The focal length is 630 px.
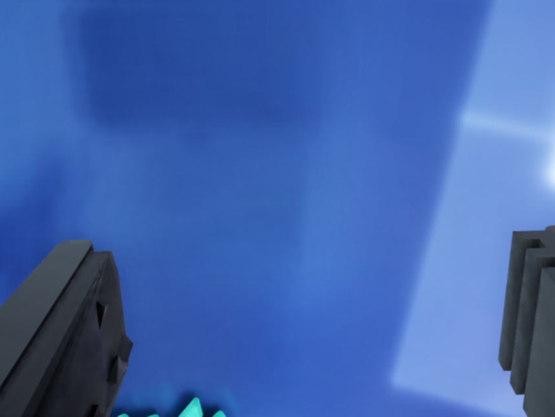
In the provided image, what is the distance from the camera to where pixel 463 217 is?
0.113m

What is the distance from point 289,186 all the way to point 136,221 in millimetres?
28

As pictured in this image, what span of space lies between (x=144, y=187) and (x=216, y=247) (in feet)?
0.055

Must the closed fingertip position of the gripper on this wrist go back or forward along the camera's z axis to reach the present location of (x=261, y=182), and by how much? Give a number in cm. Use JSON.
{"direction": "forward", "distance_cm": 4.1}

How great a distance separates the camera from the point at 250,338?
0.122 m

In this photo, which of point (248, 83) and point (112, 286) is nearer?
point (112, 286)

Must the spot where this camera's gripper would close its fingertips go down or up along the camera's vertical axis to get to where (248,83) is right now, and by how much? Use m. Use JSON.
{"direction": "up", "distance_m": 0.031}

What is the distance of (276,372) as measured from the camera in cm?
12.5

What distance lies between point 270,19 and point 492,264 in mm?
60

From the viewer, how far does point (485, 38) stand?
101mm

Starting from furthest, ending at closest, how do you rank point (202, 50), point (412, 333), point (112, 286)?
point (412, 333) → point (202, 50) → point (112, 286)

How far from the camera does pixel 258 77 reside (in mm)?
103

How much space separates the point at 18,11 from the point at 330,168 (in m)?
0.056

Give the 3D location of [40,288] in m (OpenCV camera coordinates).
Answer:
(-0.022, 0.007, 0.058)

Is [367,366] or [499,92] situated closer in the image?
[499,92]

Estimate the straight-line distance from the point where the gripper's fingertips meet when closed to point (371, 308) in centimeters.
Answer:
5.3

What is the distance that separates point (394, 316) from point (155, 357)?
47 mm

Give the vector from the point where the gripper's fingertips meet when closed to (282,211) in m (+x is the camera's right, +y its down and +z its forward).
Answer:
(-0.004, -0.010, 0.043)

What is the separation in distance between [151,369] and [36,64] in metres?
0.061

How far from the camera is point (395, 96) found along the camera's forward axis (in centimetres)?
10.4

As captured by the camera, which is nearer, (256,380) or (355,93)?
(355,93)

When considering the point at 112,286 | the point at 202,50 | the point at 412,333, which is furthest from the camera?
the point at 412,333

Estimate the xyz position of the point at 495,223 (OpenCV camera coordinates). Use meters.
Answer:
(0.039, 0.003, 0.113)

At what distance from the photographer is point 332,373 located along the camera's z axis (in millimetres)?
125

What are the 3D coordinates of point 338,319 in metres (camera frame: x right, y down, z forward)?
(0.012, 0.021, 0.121)

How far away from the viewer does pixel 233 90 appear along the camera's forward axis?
0.341ft

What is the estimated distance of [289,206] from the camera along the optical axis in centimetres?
11.2
